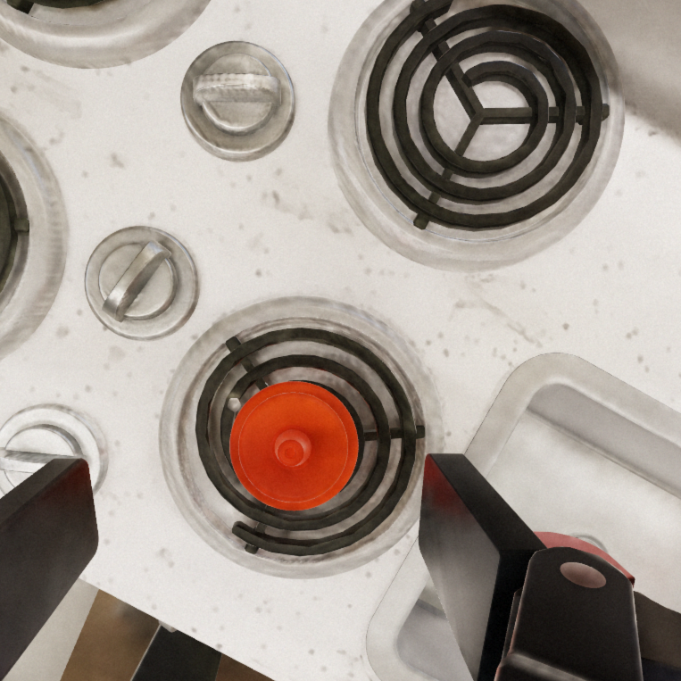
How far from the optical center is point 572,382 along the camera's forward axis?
0.773ft

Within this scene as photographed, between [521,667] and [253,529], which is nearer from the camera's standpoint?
[521,667]

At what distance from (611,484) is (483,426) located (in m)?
0.136

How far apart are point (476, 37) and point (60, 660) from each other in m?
0.985

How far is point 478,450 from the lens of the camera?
0.230 meters

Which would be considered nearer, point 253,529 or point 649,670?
point 649,670

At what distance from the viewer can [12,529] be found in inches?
2.58

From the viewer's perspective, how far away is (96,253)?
0.214 meters

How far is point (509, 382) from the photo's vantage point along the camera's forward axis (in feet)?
0.767

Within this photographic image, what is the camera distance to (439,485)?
0.087 m

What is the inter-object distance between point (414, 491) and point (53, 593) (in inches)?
6.51

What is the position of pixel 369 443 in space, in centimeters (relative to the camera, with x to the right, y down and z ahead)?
(1.3, 5.1, 22.0)

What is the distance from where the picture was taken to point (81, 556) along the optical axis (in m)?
0.085

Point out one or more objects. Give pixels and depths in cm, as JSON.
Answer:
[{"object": "stove knob", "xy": [241, 84], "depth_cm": 21.2}]

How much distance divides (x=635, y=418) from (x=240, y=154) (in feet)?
0.736

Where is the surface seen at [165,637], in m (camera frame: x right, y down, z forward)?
(-0.188, 0.320, 0.455)

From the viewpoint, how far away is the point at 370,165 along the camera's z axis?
0.749 feet
